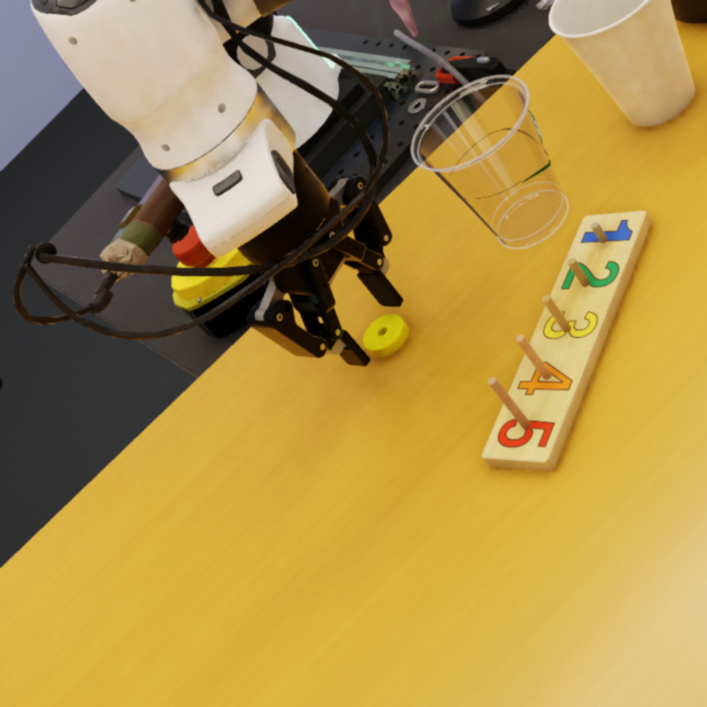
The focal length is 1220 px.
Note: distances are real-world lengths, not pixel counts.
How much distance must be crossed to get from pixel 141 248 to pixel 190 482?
0.706 ft

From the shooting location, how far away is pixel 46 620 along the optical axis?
0.96 m

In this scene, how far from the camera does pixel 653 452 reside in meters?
0.74

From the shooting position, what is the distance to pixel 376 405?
0.90 meters

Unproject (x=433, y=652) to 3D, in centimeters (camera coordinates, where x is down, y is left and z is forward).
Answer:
(17.9, -4.8, 73.2)

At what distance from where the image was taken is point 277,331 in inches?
33.32

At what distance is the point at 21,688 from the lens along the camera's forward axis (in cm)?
92.2

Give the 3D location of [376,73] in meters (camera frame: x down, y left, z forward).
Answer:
(-0.302, -0.025, 1.317)

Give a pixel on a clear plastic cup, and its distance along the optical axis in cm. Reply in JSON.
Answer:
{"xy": [491, 115], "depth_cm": 91.7}

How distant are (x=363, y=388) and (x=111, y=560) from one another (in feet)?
0.80

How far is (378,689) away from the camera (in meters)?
0.74

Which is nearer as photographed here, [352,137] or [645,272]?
[645,272]

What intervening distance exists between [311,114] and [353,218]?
1.575ft

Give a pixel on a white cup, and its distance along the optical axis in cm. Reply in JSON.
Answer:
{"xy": [647, 40], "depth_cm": 86.8}

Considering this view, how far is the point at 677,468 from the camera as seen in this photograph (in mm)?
719

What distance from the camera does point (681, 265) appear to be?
0.82 meters

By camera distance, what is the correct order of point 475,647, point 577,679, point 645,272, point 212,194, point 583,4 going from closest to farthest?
point 577,679
point 475,647
point 212,194
point 645,272
point 583,4

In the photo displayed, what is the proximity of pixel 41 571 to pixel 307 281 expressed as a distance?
348 mm

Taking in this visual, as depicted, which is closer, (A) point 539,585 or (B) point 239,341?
(A) point 539,585

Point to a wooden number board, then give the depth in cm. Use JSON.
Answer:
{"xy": [538, 381], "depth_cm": 81.0}
